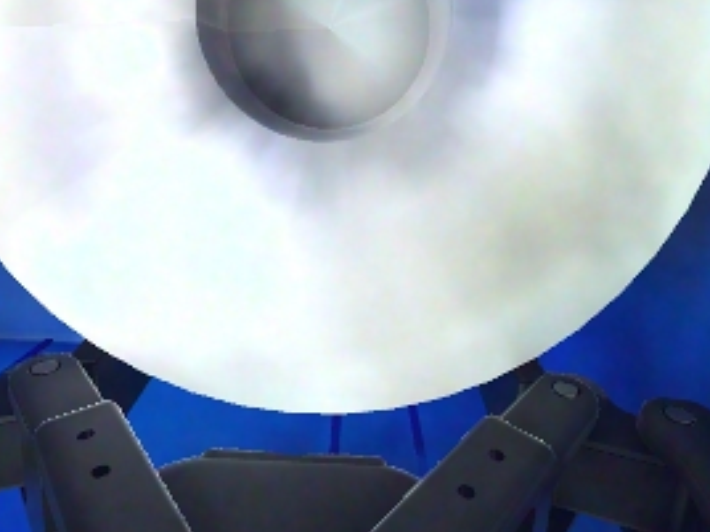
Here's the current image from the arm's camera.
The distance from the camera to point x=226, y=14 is 11.4 centimeters.
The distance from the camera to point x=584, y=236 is 11.0 centimeters.
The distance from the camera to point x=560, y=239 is 11.0 centimeters.
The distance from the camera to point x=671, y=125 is 10.3 centimeters.
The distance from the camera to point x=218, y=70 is 10.5 centimeters.
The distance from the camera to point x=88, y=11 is 9.7 centimeters.
